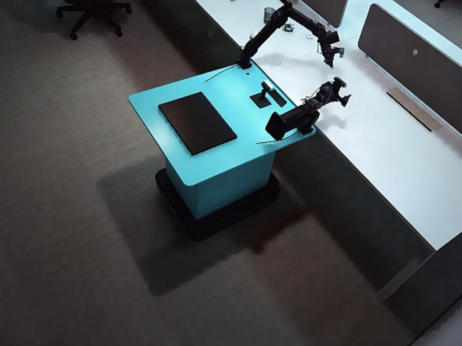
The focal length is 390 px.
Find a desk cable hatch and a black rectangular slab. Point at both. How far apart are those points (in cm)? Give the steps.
Desk cable hatch: at (406, 101), depth ≈ 237.1 cm
Black rectangular slab: at (206, 121), depth ≈ 203.7 cm
Offset across the image ≈ 117.3 cm
Depth offset = 237.1 − 203.7 = 33.4 cm
Straight-line distance = √(offset across the image² + depth offset²) = √(117.3² + 33.4²) = 122.0 cm
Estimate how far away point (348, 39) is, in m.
2.693
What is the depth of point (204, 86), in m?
2.238
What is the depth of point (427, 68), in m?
2.233
